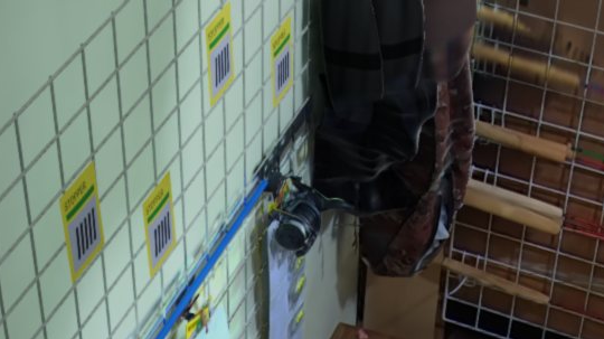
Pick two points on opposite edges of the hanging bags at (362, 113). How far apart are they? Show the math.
Physical span ≈ 14.7 cm
Opposite edges: (323, 112), (432, 115)
Span in pixels = √((432 − 323)² + (115 − 112)²) = 109 px
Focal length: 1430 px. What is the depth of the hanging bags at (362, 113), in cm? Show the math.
Distance from the camera = focal length × physical span ÷ span in pixels = 1430 × 14.7 ÷ 109 = 192.9 cm
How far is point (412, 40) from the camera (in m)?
1.87
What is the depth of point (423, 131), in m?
2.02
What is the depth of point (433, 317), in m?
2.48
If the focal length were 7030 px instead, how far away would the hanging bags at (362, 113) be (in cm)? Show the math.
Distance from the camera = focal length × physical span ÷ span in pixels = 7030 × 14.7 ÷ 109 = 948.1 cm
